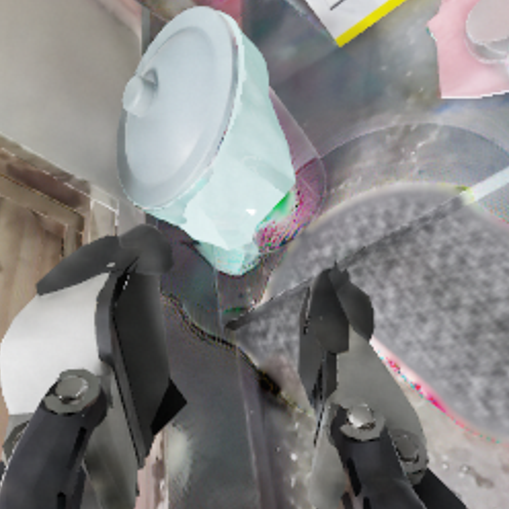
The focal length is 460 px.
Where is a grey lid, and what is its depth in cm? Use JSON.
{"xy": [150, 163], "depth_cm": 40.9}
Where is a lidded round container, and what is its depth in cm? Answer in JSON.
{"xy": [228, 206], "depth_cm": 39.5}
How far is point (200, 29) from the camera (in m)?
0.400
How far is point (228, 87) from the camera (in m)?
0.359
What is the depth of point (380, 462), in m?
0.075
